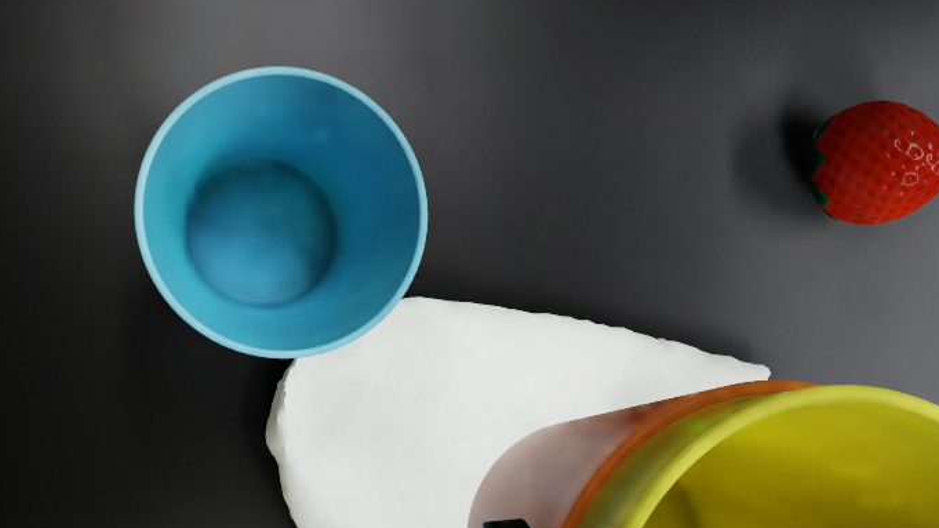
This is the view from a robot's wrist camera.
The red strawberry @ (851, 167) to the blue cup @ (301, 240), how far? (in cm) About 20.1 centimetres apart.
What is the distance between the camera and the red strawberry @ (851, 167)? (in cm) The depth is 37.2 centimetres.
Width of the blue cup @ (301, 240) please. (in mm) Close to 80 millimetres.
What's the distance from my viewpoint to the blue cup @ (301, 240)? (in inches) It's 14.1 inches away.
